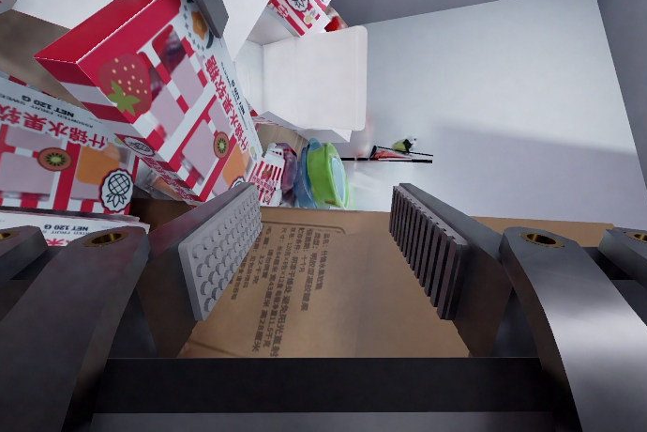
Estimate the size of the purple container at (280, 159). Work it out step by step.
Actual size ~ 17.5 cm
Edge pixels: (280, 142), (280, 189)
Apparent size = 189 - 142 = 47 px
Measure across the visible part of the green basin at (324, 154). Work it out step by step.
Actual size ~ 23.7 cm
Edge pixels: (318, 148), (338, 207)
Apparent size = sqrt((338 - 318)**2 + (207 - 148)**2) = 62 px
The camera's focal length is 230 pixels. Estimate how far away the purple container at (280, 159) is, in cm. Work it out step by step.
Distance = focal length * actual size / apparent size = 230 * 17.5 / 47 = 85.6 cm
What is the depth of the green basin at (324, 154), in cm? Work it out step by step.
Distance = focal length * actual size / apparent size = 230 * 23.7 / 62 = 87.9 cm
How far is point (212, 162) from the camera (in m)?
0.229
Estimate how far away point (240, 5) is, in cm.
32.4
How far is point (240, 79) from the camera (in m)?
0.627
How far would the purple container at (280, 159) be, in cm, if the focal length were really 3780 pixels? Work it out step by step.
Distance = focal length * actual size / apparent size = 3780 * 17.5 / 47 = 1407.4 cm
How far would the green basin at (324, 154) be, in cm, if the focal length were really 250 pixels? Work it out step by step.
Distance = focal length * actual size / apparent size = 250 * 23.7 / 62 = 95.6 cm
